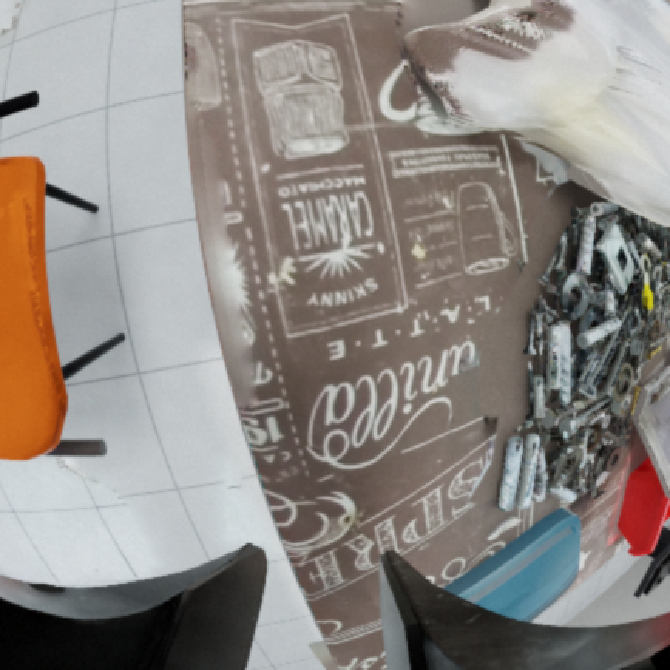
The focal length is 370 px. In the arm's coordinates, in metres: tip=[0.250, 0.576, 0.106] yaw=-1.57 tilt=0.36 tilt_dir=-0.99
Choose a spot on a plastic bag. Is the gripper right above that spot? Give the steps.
Plastic bag: at (559, 30)
Spot straight below the gripper: (287, 458)
Offset right in the image ~ 0.105 m
Offset up in the image ~ 0.188 m
Image right, in the arm's axes = (cos(yaw), sin(yaw)) = (cos(-1.57), sin(-1.57)) = (0.001, -1.000)
Image up, in the arm's axes = (-sin(yaw), cos(yaw)) = (1.000, 0.001)
Move = offset right * image right + offset up * image up = 0.105 * (0.001, -1.000) + 0.188 * (1.000, 0.001) = (0.188, -0.105) m
New position = tip + move = (0.250, 0.576) + (0.188, -0.105) = (0.438, 0.471) m
Distance to move = sqrt(0.188**2 + (-0.105)**2) = 0.215 m
Lined up (within 0.02 m)? 0.215 >= 0.02, so no
